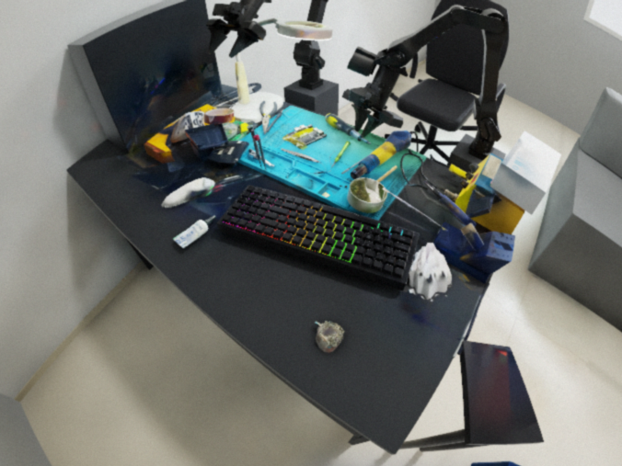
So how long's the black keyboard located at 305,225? about 37.0cm
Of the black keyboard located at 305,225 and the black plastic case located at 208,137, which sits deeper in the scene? the black plastic case
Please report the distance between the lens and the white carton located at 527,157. about 52.8cm
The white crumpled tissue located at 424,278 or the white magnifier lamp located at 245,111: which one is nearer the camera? the white crumpled tissue
